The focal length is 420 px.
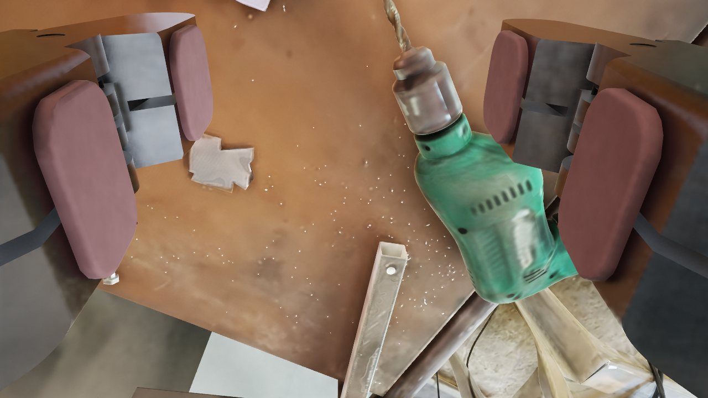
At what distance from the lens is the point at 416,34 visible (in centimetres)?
32.6

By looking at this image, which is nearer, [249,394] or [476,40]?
[476,40]

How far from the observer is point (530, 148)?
11.4 centimetres

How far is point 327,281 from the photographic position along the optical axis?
0.426m

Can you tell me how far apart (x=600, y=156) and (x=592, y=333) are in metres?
1.695

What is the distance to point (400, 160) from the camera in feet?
1.218

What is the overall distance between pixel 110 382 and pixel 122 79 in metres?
1.148

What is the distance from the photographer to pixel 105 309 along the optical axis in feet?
3.751

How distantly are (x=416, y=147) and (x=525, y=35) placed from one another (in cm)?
25.5

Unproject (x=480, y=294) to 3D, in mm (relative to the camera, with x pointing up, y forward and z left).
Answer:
(-86, 379, -115)

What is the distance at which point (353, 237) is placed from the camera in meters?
0.405

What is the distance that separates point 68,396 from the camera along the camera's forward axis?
92.7cm

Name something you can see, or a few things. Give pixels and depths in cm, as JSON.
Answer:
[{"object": "green electric drill", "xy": [462, 193], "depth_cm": 31.6}]

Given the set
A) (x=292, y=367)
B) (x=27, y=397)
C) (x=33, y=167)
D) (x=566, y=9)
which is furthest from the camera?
(x=292, y=367)

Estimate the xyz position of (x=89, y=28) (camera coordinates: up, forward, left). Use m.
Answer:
(0.042, 0.104, 0.065)

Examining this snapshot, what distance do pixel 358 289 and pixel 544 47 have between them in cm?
35.8

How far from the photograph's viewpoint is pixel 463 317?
454 millimetres

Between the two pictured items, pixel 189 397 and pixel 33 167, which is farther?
pixel 189 397
